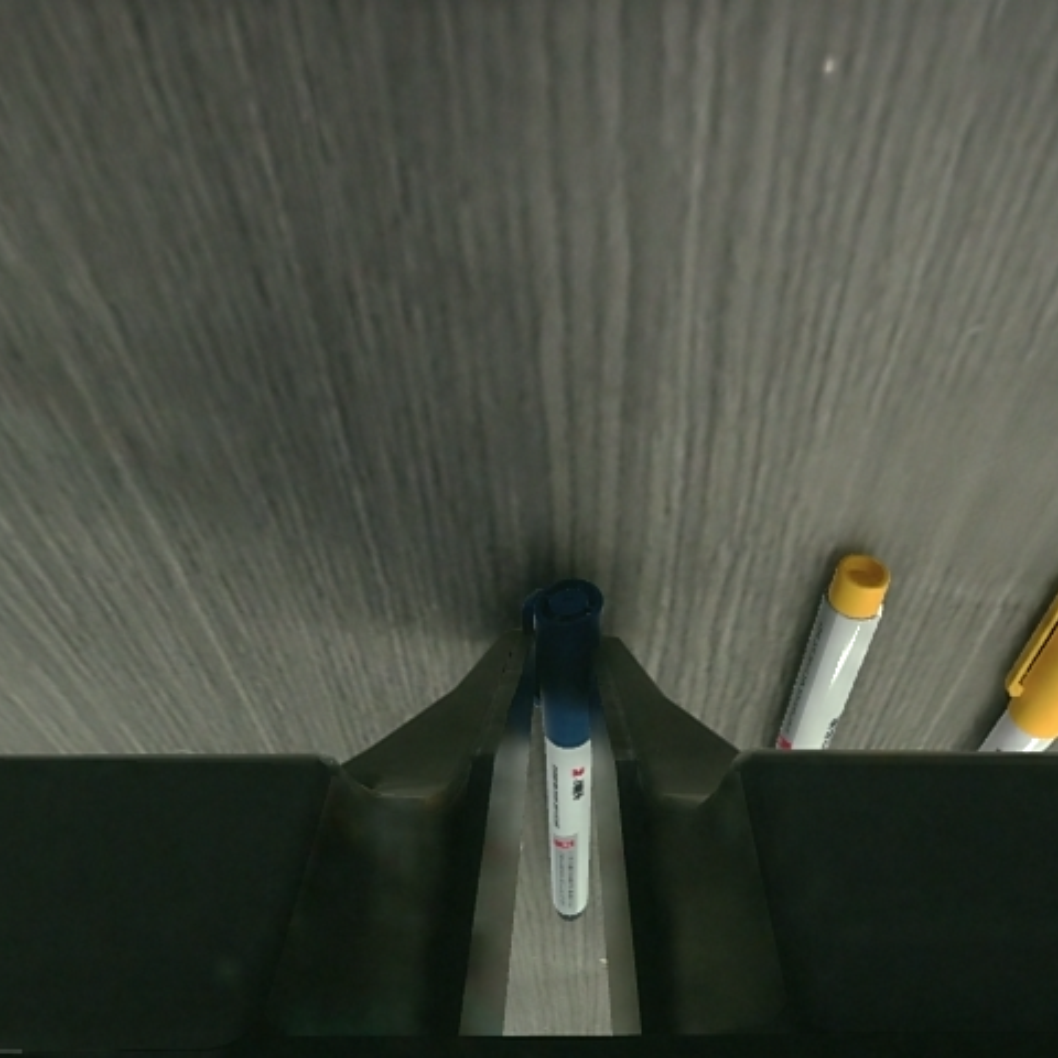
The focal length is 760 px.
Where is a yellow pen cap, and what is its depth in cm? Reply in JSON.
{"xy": [1054, 702], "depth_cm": 14.9}
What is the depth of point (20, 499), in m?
0.132
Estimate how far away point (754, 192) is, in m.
0.095
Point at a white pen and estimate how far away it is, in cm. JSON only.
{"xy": [856, 583], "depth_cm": 13.0}
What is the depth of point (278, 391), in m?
0.116
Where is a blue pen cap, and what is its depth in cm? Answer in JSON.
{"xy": [563, 699], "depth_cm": 14.4}
